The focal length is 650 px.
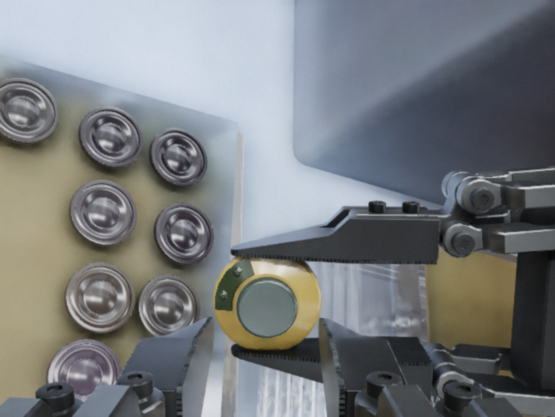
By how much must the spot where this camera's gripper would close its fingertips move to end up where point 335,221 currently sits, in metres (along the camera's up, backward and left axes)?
(0.029, -0.017, -0.021)

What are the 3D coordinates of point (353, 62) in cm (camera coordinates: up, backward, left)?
(9.4, -41.8, -4.9)

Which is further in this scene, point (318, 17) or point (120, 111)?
point (318, 17)

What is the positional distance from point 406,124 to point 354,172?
0.07m

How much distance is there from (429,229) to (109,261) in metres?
0.19

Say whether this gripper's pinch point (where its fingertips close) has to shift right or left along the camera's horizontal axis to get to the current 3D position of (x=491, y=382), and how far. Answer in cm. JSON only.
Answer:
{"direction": "right", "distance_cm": 6.5}

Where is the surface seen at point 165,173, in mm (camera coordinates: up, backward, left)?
(18, -337, 59)

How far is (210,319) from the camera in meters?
0.17

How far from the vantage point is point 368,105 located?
397mm

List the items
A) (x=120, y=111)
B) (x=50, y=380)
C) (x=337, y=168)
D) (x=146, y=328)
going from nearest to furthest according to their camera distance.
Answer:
(x=50, y=380), (x=146, y=328), (x=120, y=111), (x=337, y=168)

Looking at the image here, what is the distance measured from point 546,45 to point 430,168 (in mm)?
143

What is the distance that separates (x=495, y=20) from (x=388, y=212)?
19.0 cm

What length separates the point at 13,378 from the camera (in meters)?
0.28

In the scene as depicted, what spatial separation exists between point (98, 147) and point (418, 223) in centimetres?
19.3

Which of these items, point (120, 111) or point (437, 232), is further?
point (120, 111)

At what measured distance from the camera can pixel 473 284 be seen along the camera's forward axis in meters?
0.35

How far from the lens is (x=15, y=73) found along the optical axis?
1.045 ft

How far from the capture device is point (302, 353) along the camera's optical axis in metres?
0.20

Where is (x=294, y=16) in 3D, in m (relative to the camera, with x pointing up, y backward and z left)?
(0.145, -0.489, -0.013)

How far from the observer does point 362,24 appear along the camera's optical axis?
1.376ft

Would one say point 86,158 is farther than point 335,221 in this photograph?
Yes

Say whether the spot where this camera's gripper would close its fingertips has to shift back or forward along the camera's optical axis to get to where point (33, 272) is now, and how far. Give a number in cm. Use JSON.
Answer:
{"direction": "forward", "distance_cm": 11.6}

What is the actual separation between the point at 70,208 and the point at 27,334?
5.9cm

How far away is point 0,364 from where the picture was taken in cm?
27.8

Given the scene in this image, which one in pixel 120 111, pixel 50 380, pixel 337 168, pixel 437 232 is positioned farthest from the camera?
pixel 337 168

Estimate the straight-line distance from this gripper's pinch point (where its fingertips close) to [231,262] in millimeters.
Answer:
24

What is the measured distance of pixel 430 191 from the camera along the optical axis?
1.625 ft
